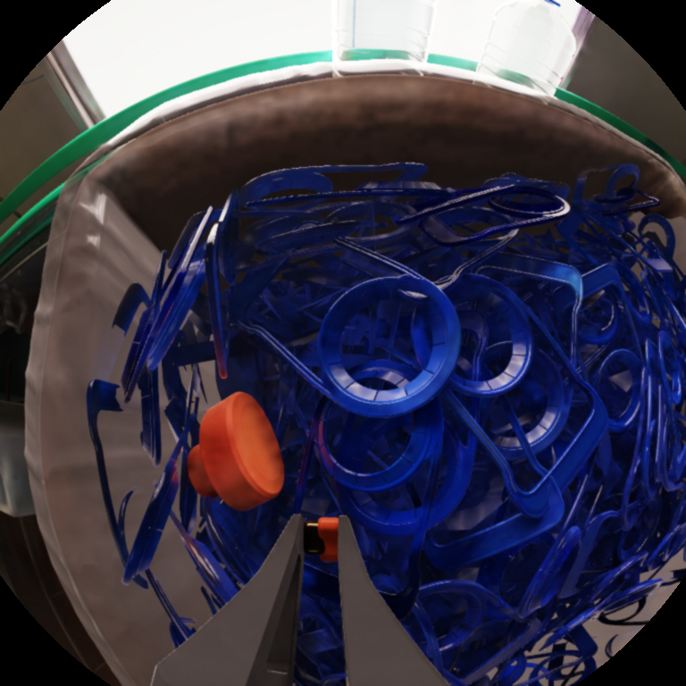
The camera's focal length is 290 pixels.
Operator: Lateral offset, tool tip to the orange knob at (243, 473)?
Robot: I'd say 3.2 centimeters to the left.
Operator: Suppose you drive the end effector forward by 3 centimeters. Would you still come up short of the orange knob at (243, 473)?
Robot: No
